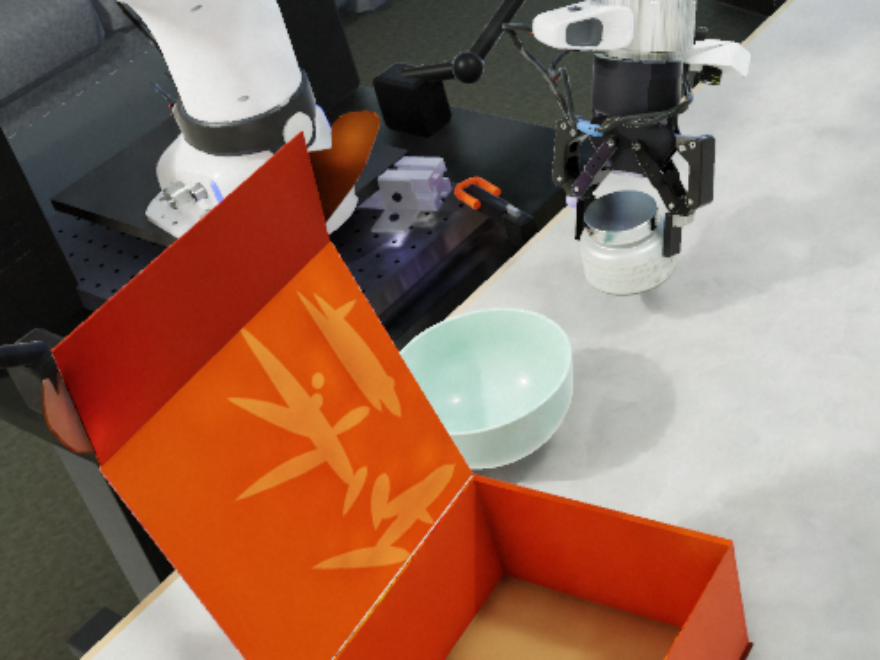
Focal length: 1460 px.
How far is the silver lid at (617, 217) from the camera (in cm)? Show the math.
Physical size ≈ 6.2 cm
Endpoints: (585, 224), (657, 209)
Apparent size = √((657 − 585)² + (224 − 209)²) = 74 px
Distance = focal length × physical size ÷ apparent size = 1460 × 6.2 ÷ 74 = 122.3 cm
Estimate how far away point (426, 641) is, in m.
0.99
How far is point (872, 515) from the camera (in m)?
1.06
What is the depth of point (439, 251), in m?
1.44
